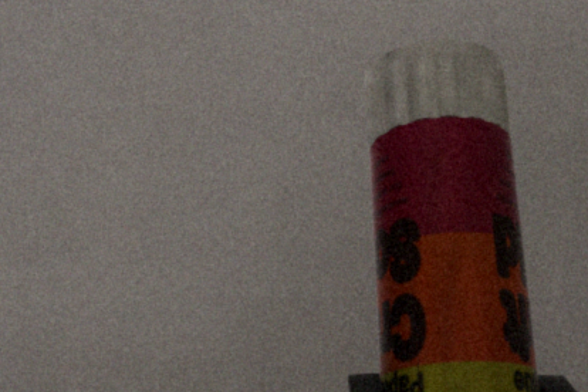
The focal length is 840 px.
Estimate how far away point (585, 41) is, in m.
0.31
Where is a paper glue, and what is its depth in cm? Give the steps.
Location: (443, 227)
Edge pixels: (375, 277), (525, 260)
Size in the image = √((525 - 375)² + (277 - 260)²) = 151 px
True size ≈ 2.8 cm
Distance from the camera = focal length × true size / size in the image = 840 × 2.8 / 151 = 15.6 cm
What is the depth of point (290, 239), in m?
0.30
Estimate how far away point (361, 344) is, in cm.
29.5
